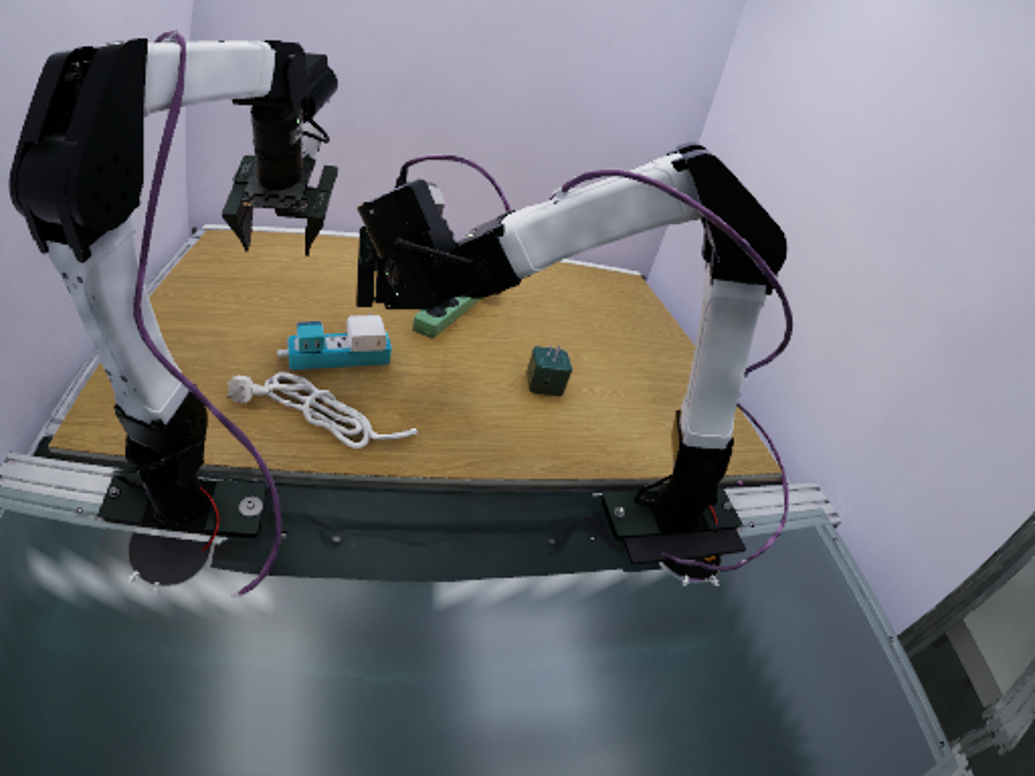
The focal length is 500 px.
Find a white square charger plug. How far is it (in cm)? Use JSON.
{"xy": [372, 330], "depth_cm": 70.4}
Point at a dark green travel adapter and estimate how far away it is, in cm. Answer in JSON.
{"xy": [552, 360], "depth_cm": 75.2}
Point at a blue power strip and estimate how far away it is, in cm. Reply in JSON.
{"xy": [336, 358], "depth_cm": 69.8}
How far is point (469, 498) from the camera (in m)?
0.585
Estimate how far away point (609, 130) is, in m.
1.054
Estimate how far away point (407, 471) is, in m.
0.591
